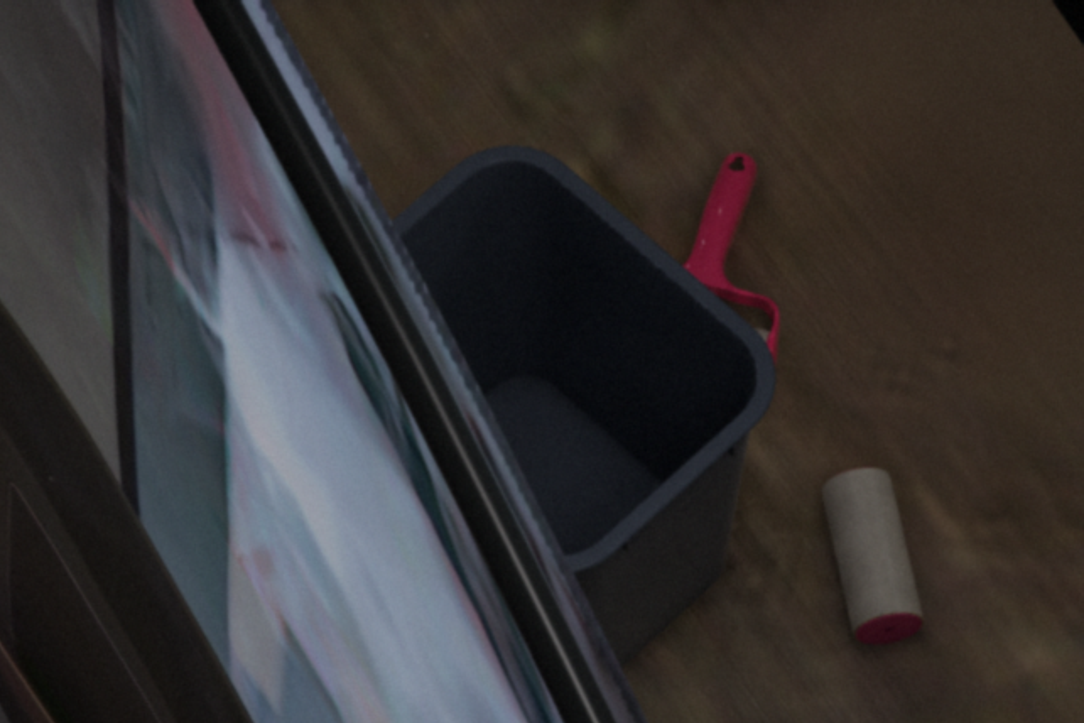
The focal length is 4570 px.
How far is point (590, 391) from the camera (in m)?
2.807
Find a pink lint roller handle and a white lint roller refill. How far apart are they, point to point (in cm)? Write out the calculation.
Pink lint roller handle: at (710, 266), depth: about 283.3 cm
White lint roller refill: at (880, 565), depth: about 273.9 cm
Offset across the image: about 20.8 cm
Depth offset = 283.3 - 273.9 = 9.4 cm
Distance = sqrt(offset across the image^2 + depth offset^2) = sqrt(20.8^2 + 9.4^2) = 22.8 cm
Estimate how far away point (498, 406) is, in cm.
284.3
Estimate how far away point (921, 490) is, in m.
2.806
